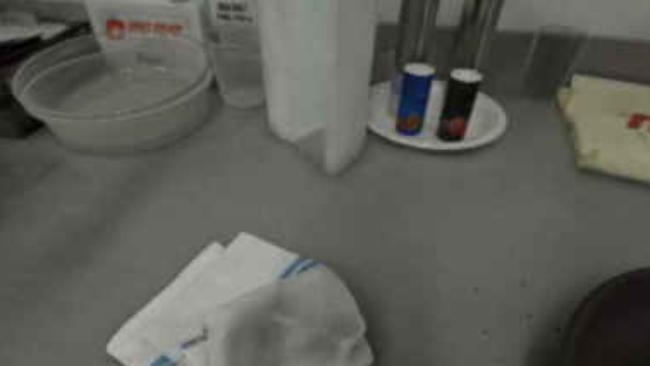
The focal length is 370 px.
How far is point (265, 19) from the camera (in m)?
0.446
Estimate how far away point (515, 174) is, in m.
0.492
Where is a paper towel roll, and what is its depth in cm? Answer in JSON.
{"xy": [336, 23], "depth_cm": 35.8}
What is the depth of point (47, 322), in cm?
32.9
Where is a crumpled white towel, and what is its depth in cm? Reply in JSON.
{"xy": [220, 327], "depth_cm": 22.0}
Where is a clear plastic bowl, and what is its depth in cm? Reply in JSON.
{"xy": [90, 78], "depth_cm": 61.2}
